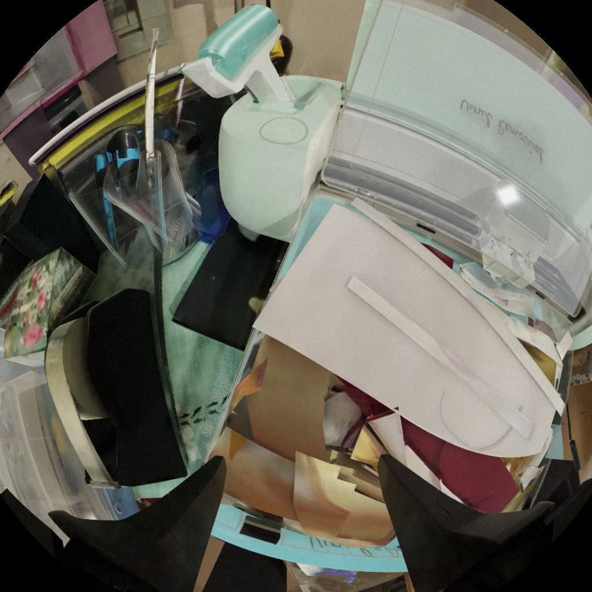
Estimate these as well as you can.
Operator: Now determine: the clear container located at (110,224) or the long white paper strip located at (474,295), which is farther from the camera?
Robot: The clear container is the farther one.
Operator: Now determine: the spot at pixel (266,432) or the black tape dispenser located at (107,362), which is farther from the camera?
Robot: The black tape dispenser located at (107,362) is the farther one.
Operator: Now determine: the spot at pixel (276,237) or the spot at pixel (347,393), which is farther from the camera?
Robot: The spot at pixel (276,237) is the farther one.
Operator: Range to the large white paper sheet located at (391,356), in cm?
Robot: Approximately 14 centimetres.
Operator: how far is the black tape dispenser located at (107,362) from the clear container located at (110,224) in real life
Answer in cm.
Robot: roughly 13 centimetres
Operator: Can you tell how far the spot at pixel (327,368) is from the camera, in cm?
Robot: That's 14 centimetres.
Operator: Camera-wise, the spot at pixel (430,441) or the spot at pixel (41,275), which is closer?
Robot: the spot at pixel (430,441)
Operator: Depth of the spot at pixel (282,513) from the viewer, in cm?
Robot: Roughly 12 centimetres from the viewpoint.
